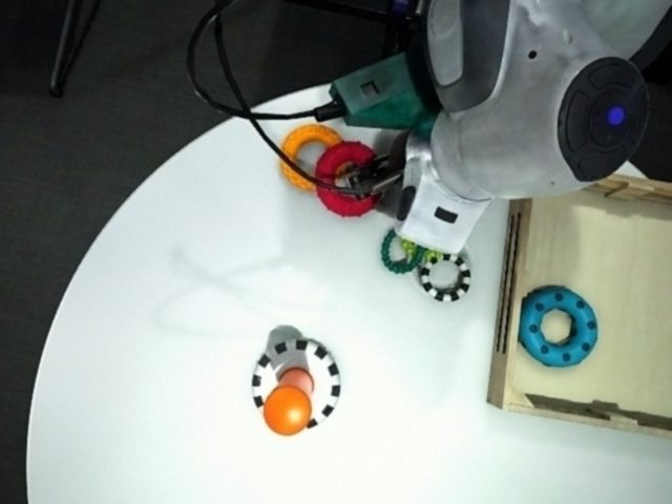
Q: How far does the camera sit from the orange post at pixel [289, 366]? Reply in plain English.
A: I'd say 57.6 cm.
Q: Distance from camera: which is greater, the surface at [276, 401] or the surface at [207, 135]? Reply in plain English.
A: Looks like the surface at [207, 135].
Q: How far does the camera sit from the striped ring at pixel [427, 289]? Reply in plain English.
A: Approximately 58.6 cm.
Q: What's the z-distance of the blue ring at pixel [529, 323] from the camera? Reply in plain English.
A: Roughly 58.7 cm from the viewpoint.
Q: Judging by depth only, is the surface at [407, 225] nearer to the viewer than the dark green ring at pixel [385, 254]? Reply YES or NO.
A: YES.
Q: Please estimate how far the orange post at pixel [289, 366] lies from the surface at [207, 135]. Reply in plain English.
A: 31.6 cm or so.
